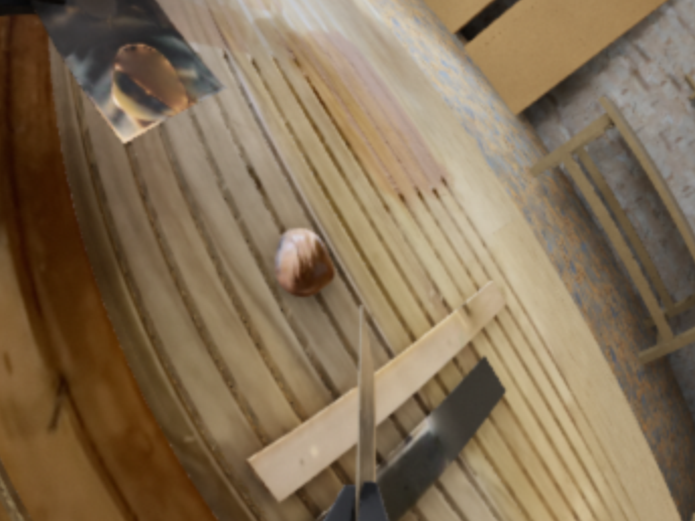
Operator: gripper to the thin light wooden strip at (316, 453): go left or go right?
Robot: left
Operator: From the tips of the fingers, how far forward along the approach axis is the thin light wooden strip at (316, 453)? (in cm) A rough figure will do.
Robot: 10 centimetres
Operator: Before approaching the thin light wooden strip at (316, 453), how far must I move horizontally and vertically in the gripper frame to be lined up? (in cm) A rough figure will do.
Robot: left by 4 centimetres, down by 10 centimetres
